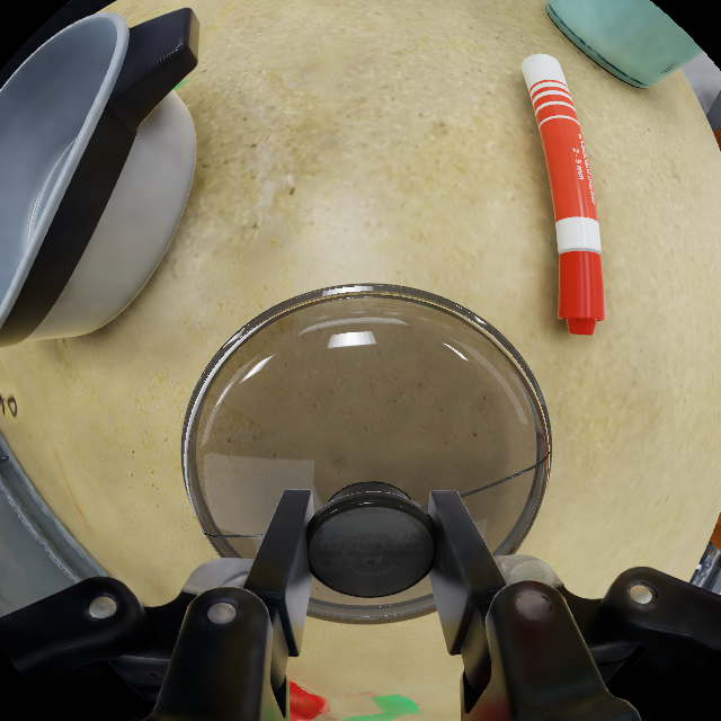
Operator: How far is the red marker near (572,178) from where the picture was taken? Measure in cm. Round it.
Robot: 8
Operator: How far is the transparent pot lid near (328,398) from where the picture was taken? Measure in cm. Round it.
Robot: 7
Operator: How far is point (294,186) from where the picture was taken? Measure in cm. Round it.
Robot: 10
Operator: How far is point (500,317) from where the picture was taken? Measure in cm. Round it.
Robot: 10
Operator: How far is point (602,444) from where the picture was taken? Measure in cm. Round it.
Robot: 11
Operator: How far is point (614,311) from where the picture was taken? Measure in cm. Round it.
Robot: 10
